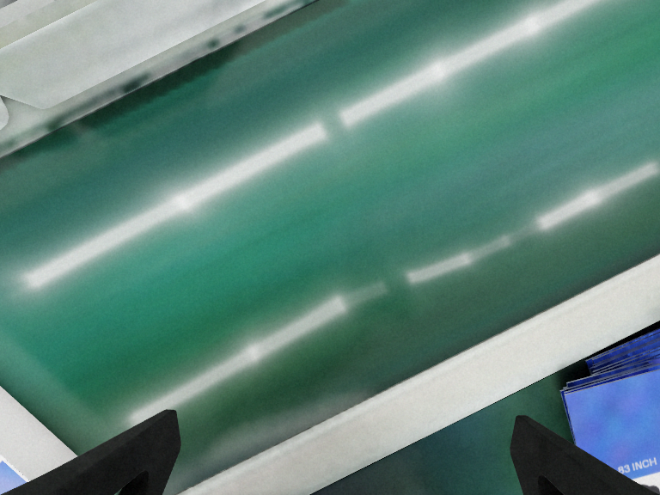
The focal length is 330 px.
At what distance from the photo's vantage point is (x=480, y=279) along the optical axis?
20.5 centimetres

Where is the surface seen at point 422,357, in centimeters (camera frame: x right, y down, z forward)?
(6.2, 7.3, 21.1)

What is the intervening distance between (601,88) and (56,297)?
374mm

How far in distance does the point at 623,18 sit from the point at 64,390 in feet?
1.413

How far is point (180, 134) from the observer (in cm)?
21.9

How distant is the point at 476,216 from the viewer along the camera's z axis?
204 mm

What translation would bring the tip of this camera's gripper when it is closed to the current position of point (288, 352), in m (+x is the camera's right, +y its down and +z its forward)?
(-0.031, 0.015, 0.121)

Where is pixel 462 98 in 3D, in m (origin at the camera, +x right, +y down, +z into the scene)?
(0.086, -0.095, 0.202)

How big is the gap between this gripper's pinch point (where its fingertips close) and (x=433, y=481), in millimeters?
165

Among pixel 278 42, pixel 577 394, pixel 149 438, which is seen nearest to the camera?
pixel 149 438

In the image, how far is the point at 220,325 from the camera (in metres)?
0.222

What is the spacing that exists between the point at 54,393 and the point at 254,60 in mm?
249

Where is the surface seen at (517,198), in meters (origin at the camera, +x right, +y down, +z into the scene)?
(0.123, -0.031, 0.201)

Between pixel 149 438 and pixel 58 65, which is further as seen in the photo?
pixel 58 65

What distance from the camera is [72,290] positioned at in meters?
0.229

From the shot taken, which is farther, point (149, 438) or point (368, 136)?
point (368, 136)

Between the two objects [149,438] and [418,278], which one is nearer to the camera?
[149,438]

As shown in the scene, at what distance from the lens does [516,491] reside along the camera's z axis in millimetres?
207

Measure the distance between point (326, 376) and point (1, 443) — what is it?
189 millimetres

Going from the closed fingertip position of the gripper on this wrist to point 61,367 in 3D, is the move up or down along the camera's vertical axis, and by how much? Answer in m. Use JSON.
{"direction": "down", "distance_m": 0.023}

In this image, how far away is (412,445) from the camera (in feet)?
0.695

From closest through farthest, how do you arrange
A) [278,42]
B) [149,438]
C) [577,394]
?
1. [149,438]
2. [577,394]
3. [278,42]

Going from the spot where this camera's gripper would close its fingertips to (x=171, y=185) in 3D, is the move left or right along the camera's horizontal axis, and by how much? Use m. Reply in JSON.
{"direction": "left", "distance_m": 0.104}

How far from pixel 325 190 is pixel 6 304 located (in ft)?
0.708

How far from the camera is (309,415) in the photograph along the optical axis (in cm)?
21.9

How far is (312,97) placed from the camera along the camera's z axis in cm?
21.0

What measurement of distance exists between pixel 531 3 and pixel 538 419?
0.268 meters
